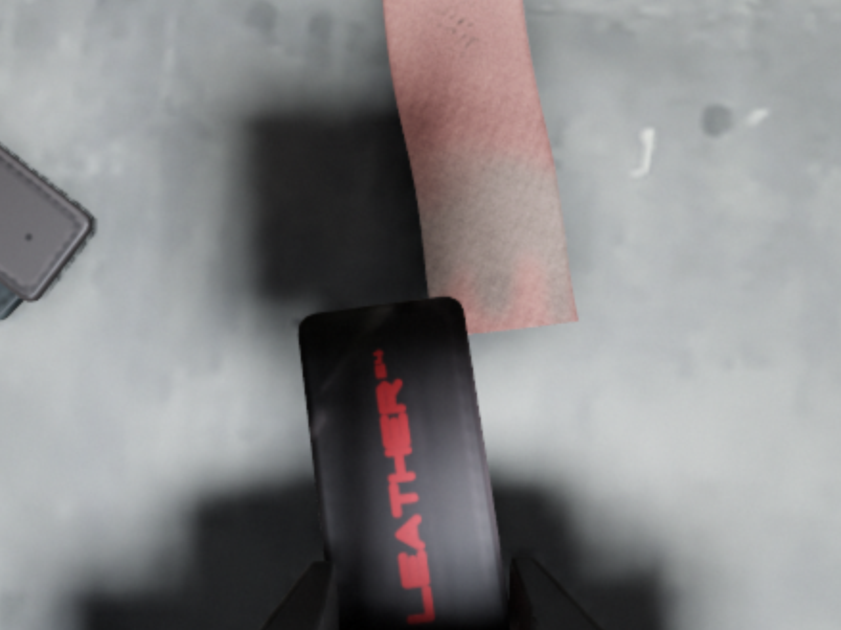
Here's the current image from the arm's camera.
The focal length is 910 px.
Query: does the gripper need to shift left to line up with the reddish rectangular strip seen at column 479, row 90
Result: no
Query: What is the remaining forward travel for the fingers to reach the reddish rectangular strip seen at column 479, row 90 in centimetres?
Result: 9.5 cm
